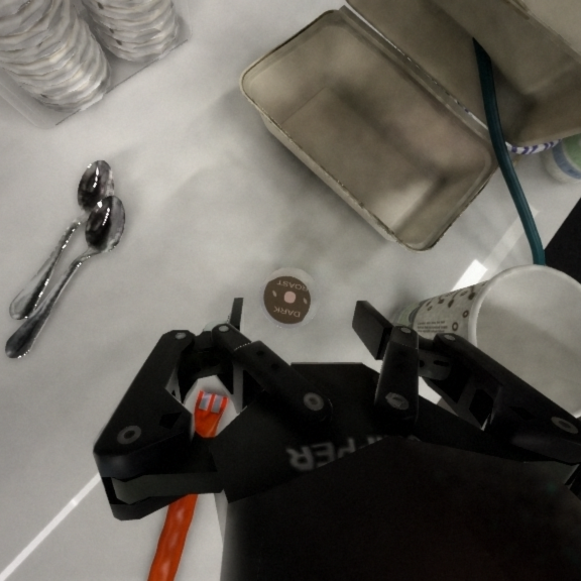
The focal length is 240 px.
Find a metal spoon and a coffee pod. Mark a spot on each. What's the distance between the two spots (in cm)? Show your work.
Metal spoon: pixel (23, 304), depth ≈ 22.0 cm
Coffee pod: pixel (298, 307), depth ≈ 19.9 cm
Gap in the image plane ≈ 24.7 cm
Depth gap = 22.0 − 19.9 = 2.1 cm
Total distance = √(gap in the image plane² + depth gap²) = √(24.7² + 2.1²) = 24.8 cm
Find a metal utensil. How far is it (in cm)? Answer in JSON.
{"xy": [112, 219], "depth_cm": 23.4}
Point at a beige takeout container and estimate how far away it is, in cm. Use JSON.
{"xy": [386, 162], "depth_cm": 27.5}
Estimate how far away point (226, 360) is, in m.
0.113
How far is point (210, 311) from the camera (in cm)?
23.7
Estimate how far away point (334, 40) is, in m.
0.260
